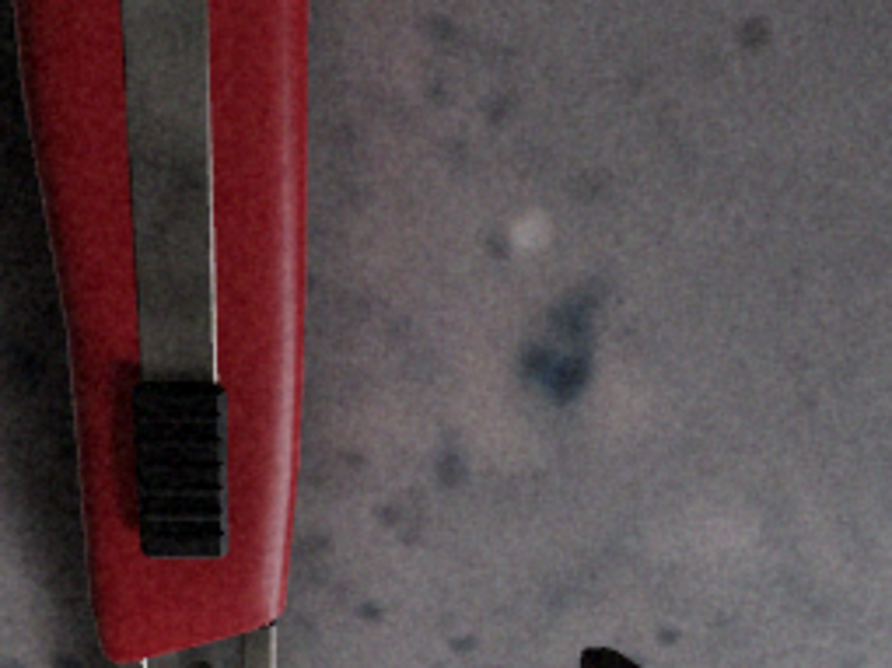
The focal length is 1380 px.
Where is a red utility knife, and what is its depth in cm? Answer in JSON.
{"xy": [176, 155], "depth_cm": 14.7}
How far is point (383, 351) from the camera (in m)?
0.18
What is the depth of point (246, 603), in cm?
18.3
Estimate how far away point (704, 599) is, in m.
0.20
